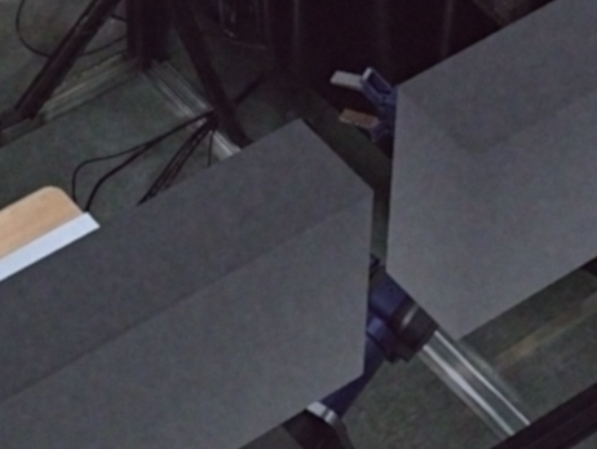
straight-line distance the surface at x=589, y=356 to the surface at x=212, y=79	3.2 feet
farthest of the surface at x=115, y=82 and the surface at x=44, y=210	the surface at x=115, y=82
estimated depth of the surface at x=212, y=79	18.8 feet
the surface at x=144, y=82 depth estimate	19.4 feet
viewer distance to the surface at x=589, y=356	18.0 feet
